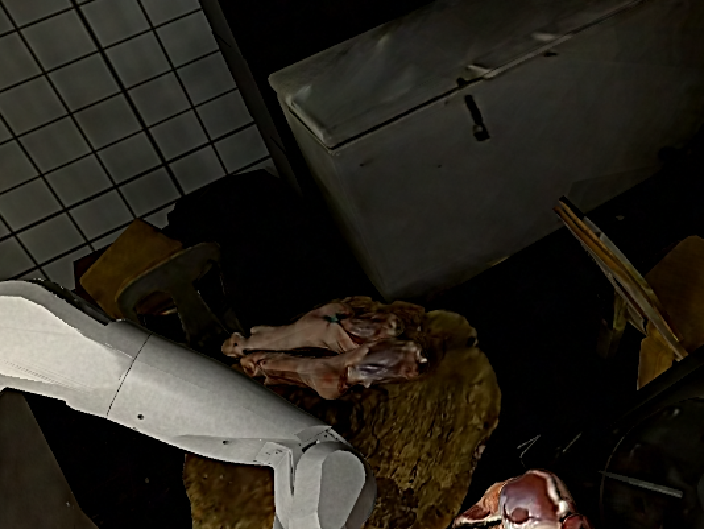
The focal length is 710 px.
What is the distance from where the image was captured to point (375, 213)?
2.363 meters

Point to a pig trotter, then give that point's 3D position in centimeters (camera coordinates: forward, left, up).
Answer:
(342,323), at (146.9, 0.7, -11.5)

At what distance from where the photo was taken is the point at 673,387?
1.171m

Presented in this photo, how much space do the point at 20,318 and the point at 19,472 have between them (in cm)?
28.9

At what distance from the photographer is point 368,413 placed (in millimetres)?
1363

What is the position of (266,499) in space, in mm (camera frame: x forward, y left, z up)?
(1302, 134, -402)

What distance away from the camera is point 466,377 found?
4.438ft

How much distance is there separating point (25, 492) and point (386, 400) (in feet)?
1.981

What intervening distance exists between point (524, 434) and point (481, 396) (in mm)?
930

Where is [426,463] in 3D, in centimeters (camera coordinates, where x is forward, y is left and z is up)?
(124.5, -13.9, -33.6)

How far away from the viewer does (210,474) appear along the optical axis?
1.393m

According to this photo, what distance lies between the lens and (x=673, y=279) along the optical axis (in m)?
1.889

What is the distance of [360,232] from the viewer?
2447 millimetres

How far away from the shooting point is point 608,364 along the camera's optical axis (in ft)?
6.762
